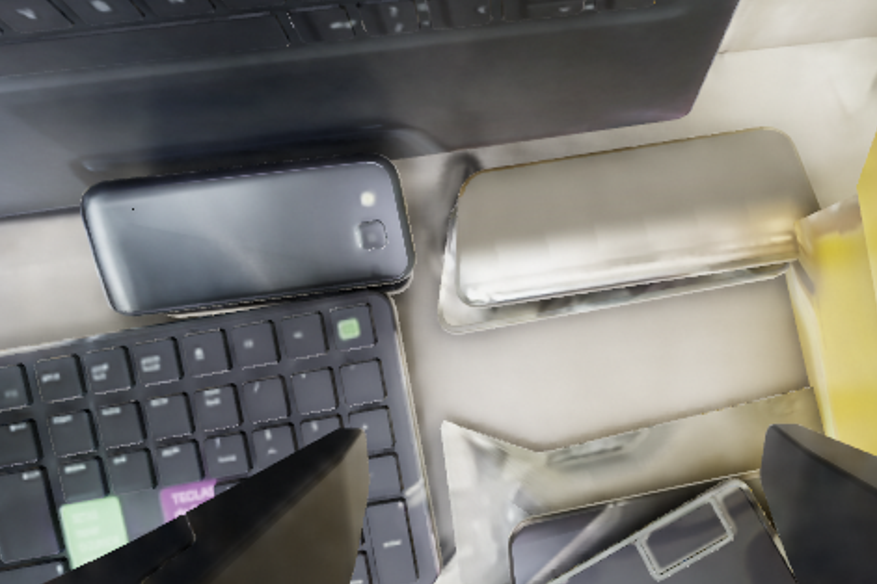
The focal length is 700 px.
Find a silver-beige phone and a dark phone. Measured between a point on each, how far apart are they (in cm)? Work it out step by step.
Silver-beige phone: pixel (546, 211), depth ≈ 28.7 cm
Dark phone: pixel (148, 248), depth ≈ 27.7 cm
Gap across the image ≈ 16.0 cm
Depth gap = 28.7 - 27.7 = 1.0 cm
Straight-line distance = √(gap across the image² + depth gap²) = √(16.0² + 1.0²) = 16.0 cm
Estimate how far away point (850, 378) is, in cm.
25.0
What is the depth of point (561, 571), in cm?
28.1
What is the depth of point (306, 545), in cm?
8.2
